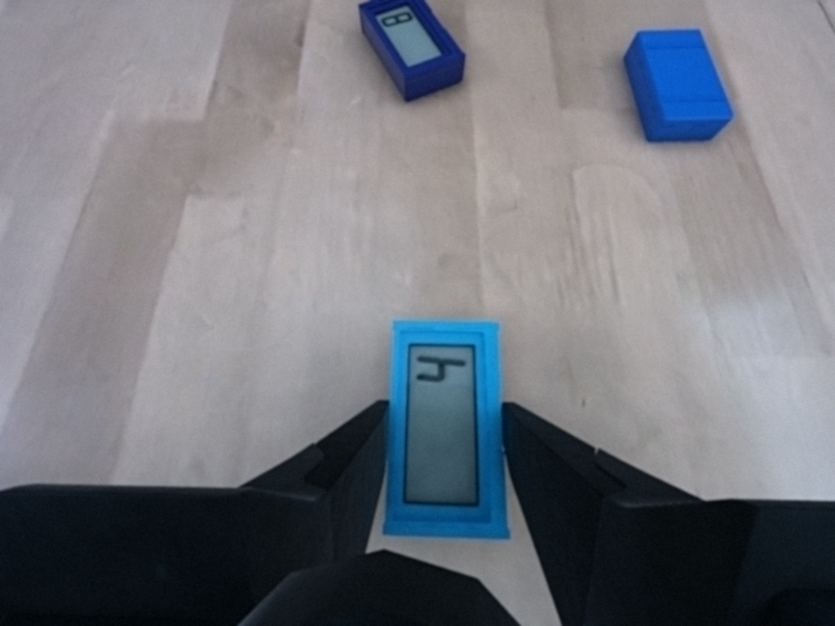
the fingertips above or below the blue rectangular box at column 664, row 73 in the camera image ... below
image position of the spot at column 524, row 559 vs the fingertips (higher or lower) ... lower
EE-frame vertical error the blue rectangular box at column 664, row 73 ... 13.2 cm up
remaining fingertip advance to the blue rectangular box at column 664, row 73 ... 10.0 cm
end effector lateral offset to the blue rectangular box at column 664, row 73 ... 11.1 cm to the right
